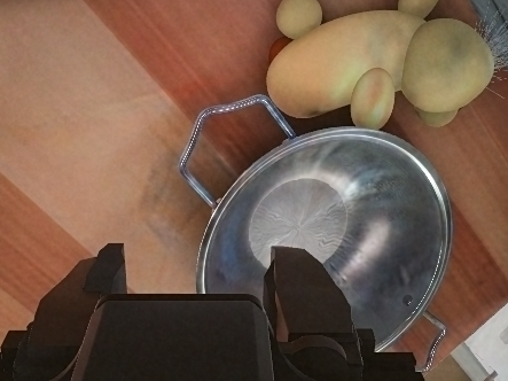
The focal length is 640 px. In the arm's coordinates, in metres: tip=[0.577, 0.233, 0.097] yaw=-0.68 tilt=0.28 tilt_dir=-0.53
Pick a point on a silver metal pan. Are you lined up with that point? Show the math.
Silver metal pan: pixel (381, 272)
Where the gripper would land: (160, 200)
Gap right in the picture ≈ 0.086 m
Gap up in the picture ≈ -0.036 m
Picture right, in the arm's axes = (cos(yaw), sin(yaw)) = (cos(-0.68), sin(-0.68)) = (0.778, -0.629)
Picture up, in the arm's axes = (-sin(yaw), cos(yaw)) = (0.629, 0.778)
Move = gap right × picture right + gap up × picture up = 0.086 × (0.778, -0.629) + (-0.036) × (0.629, 0.778) = (0.044, -0.082) m
Goal = tip + move = (0.577, 0.233) + (0.044, -0.082) = (0.621, 0.151) m
Length of the move = √(0.044² + (-0.082)²) = 0.093 m
Lined up (within 0.02 m)? 0.093 ≥ 0.02, so no
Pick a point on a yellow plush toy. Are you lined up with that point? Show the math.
Yellow plush toy: pixel (364, 54)
Where the gripper would land: (160, 200)
Gap right in the picture ≈ 0.067 m
Gap up in the picture ≈ 0.053 m
Picture right, in the arm's axes = (cos(yaw), sin(yaw)) = (cos(-0.68), sin(-0.68)) = (0.778, -0.629)
Picture up, in the arm's axes = (-sin(yaw), cos(yaw)) = (0.629, 0.778)
Move = gap right × picture right + gap up × picture up = 0.067 × (0.778, -0.629) + 0.053 × (0.629, 0.778) = (0.085, -0.001) m
Goal = tip + move = (0.577, 0.233) + (0.085, -0.001) = (0.662, 0.232) m
Length of the move = √(0.085² + (-0.001)²) = 0.085 m
Lined up (within 0.02 m)? 0.085 ≥ 0.02, so no
